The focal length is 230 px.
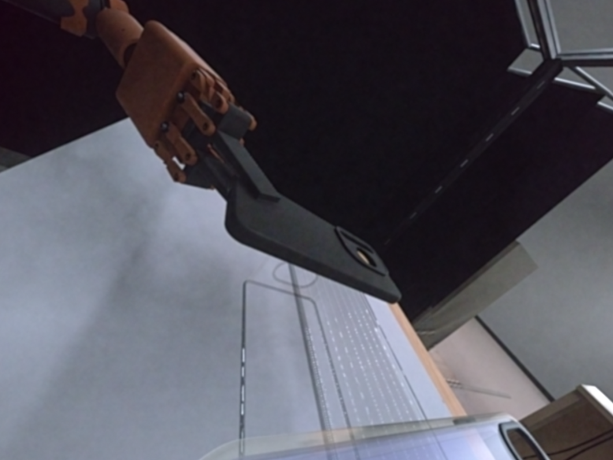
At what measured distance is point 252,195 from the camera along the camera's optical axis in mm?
157

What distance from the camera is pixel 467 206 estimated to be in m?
1.294

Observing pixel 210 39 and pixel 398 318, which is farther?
pixel 210 39

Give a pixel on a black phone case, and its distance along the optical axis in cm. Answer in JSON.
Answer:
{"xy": [273, 227], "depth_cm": 14.2}

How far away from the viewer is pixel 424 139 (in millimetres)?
1286

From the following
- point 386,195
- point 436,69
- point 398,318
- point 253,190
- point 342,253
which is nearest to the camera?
point 253,190

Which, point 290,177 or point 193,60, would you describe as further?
point 290,177

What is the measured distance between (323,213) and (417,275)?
0.749 m

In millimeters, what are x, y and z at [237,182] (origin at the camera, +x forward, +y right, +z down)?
(159, -44, -32)

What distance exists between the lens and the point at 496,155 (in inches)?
49.13

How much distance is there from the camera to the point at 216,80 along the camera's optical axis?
0.206 meters

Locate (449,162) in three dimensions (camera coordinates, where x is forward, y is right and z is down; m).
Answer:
(1.232, 0.831, -0.393)

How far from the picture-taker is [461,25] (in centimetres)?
99.8

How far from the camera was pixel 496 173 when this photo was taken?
1.226 metres

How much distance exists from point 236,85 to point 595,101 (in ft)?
5.735

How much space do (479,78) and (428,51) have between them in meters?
0.346

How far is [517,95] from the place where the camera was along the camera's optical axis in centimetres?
105.4

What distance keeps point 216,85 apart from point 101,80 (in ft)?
3.864
